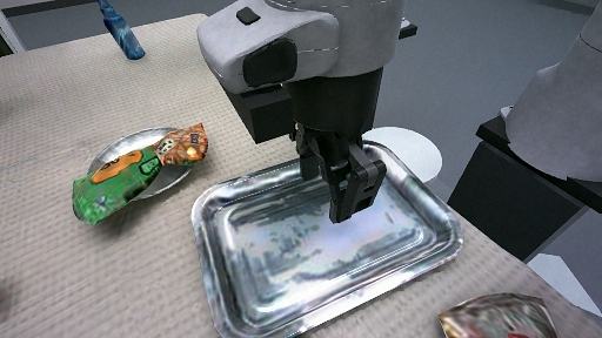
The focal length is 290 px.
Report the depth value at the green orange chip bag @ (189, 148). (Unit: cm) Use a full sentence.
The image puts the green orange chip bag @ (189, 148) at a depth of 37 cm.

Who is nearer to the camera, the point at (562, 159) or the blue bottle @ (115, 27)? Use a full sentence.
Depth-wise, of the point at (562, 159) and the blue bottle @ (115, 27), the nearer is the point at (562, 159).

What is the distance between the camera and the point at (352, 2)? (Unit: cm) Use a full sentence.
From the viewpoint of this photo, the point at (352, 2) is 15 cm away.

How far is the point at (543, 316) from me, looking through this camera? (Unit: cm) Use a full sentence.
The z-distance from the camera to the point at (543, 316) is 24 cm.

